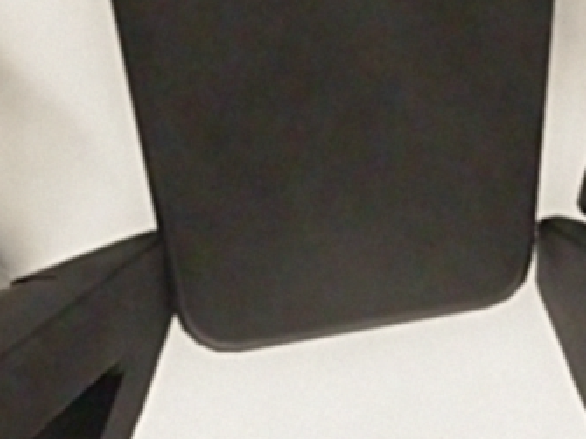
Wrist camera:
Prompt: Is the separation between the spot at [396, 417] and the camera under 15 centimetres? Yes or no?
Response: No

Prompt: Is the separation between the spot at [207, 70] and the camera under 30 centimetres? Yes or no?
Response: Yes

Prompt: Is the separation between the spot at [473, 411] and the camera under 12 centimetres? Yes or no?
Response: No

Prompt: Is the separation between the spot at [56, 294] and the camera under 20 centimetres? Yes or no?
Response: Yes

